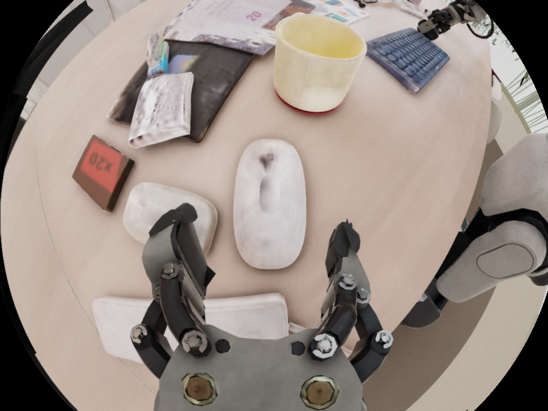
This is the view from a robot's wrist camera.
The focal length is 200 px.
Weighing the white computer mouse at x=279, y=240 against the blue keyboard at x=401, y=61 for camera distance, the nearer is the white computer mouse.
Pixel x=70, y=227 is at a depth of 19.0 cm.
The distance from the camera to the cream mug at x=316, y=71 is 14.6 cm.
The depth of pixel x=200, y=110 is 20.5 cm.
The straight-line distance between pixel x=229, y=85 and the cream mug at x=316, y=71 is 11.7 cm.
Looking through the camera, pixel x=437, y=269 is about 19.0 cm away.
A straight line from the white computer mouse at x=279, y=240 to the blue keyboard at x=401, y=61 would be 35.4 cm long.
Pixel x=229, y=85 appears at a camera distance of 21.1 cm.
